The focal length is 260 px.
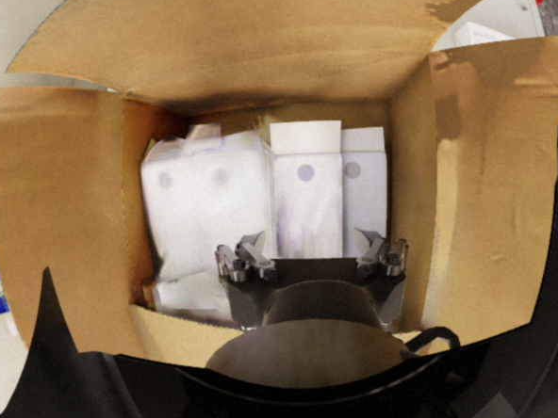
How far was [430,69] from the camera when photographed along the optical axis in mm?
158

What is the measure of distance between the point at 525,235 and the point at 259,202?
0.229 m

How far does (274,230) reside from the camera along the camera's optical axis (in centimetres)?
28.0

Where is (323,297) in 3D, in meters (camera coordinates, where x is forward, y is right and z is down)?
(0.084, 0.015, 0.030)

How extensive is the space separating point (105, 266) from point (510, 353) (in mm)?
302

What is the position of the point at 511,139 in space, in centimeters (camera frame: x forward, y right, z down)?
(11.9, 15.3, -4.8)

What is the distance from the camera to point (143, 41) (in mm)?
152

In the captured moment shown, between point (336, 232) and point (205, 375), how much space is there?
269 mm

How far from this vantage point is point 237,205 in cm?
25.8

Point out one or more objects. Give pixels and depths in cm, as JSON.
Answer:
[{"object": "white rectangular package", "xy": [165, 211], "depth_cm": 27.6}]

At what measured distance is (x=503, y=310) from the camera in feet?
0.420

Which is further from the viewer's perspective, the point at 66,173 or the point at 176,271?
the point at 176,271

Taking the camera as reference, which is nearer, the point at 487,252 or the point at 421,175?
the point at 487,252

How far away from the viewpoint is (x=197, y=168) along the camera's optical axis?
0.857 feet

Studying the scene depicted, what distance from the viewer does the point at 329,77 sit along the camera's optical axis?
0.236 m

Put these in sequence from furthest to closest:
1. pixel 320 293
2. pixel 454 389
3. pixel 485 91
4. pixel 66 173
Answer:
pixel 66 173 > pixel 485 91 > pixel 320 293 > pixel 454 389

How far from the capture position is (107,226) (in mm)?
234

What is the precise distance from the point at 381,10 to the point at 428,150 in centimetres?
11.9
